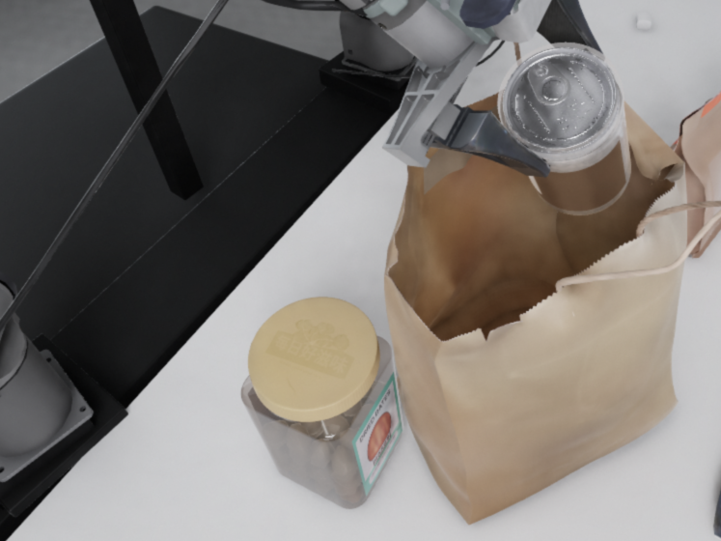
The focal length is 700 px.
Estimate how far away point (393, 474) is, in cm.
58.0
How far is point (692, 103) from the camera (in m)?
0.92
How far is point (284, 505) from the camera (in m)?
0.56
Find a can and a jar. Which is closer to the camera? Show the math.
Can: at (539, 110), depth ~ 40.5 cm
Jar: at (320, 405), depth ~ 46.0 cm
Depths: 40.5 < 46.0
Closer: can
